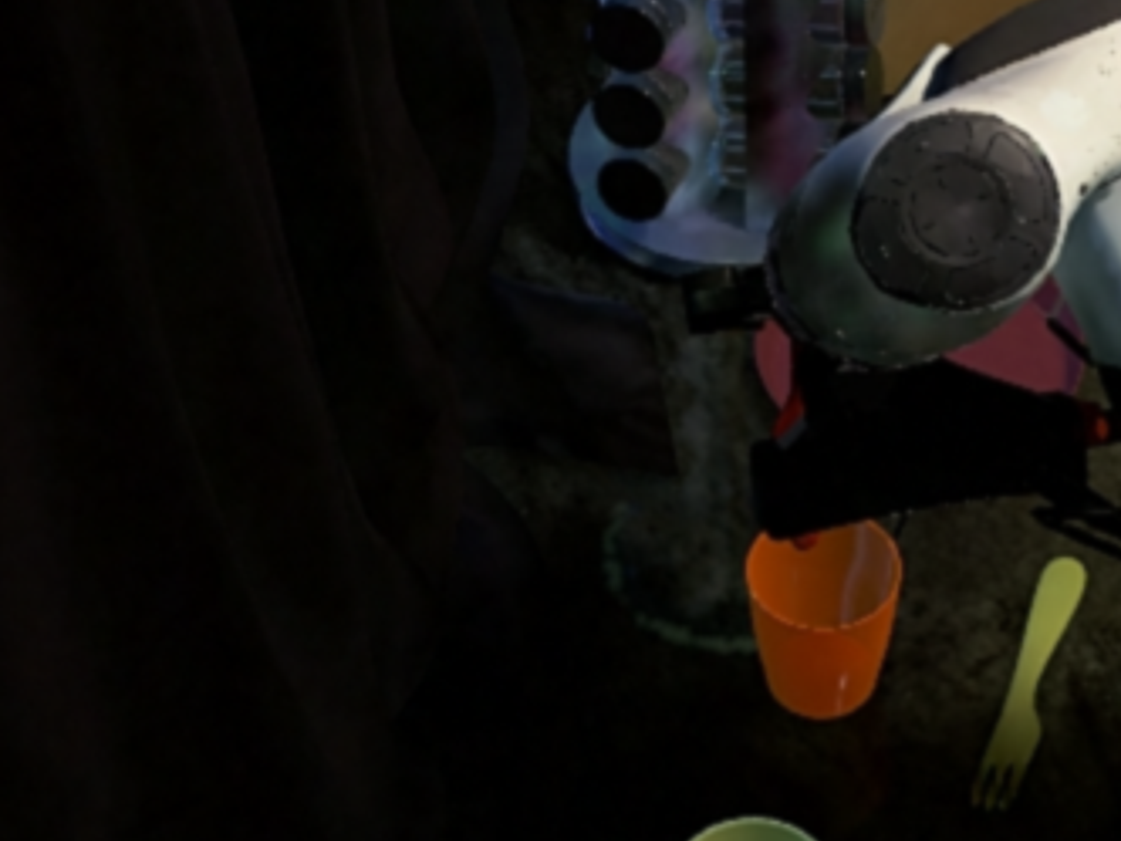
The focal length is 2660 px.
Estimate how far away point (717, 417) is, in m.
1.48
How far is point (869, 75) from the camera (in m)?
1.53
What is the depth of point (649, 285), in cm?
155.7
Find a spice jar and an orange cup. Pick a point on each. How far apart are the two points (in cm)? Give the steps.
Spice jar: at (639, 96), depth: about 146.8 cm
Orange cup: at (828, 619), depth: about 136.5 cm
Difference in the image plane: about 28.9 cm
Depth difference = 146.8 - 136.5 = 10.3 cm
Straight-line distance = sqrt(difference in the image plane^2 + depth difference^2) = sqrt(28.9^2 + 10.3^2) = 30.7 cm
